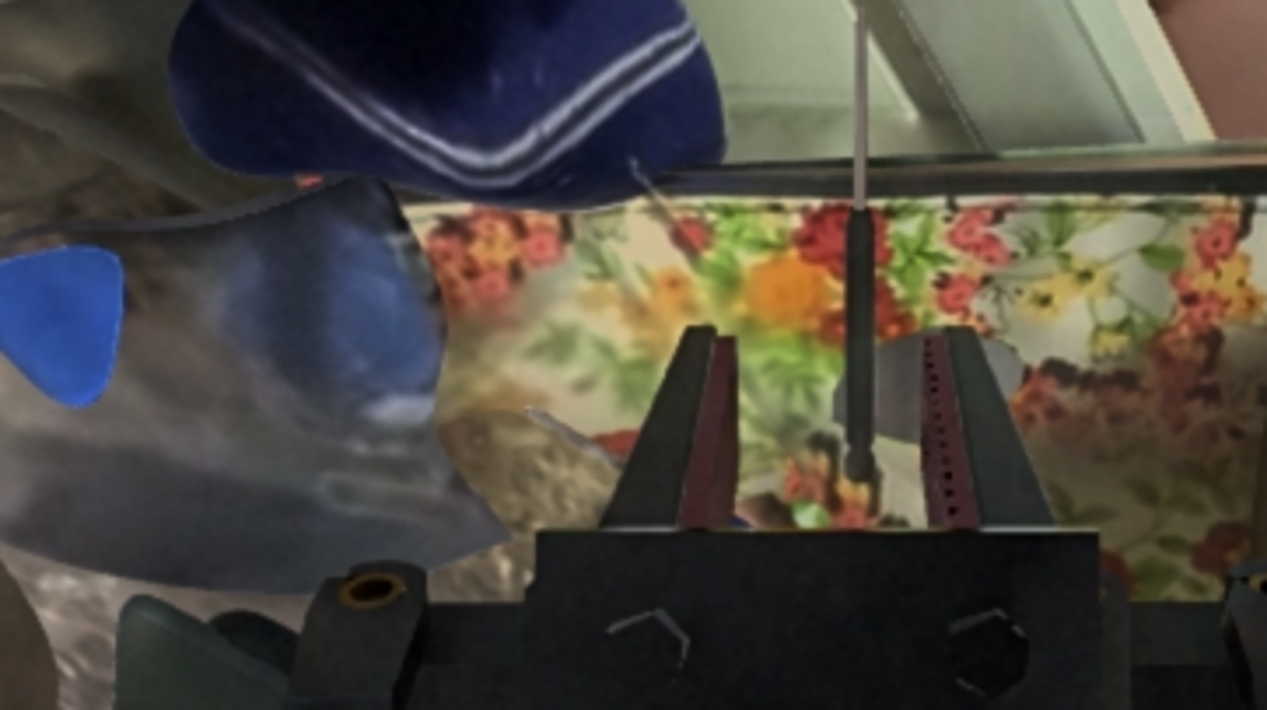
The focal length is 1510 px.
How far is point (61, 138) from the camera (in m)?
0.235
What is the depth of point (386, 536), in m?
0.247
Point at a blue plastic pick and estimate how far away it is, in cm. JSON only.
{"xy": [64, 348], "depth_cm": 23.3}
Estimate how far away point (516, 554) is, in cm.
25.9
